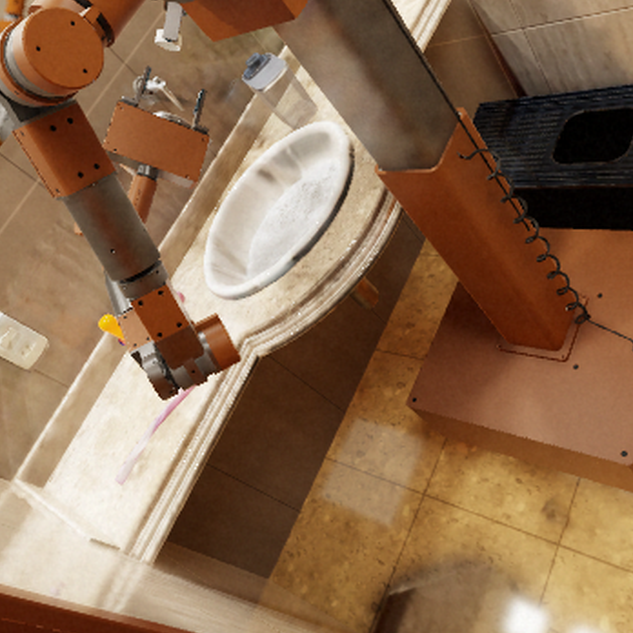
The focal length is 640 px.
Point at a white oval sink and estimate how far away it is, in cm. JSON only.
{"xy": [261, 186], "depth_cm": 158.5}
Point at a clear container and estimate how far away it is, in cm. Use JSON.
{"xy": [286, 106], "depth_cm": 152.9}
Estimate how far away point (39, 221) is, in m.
1.306
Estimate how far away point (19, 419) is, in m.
1.314
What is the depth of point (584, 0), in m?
1.531
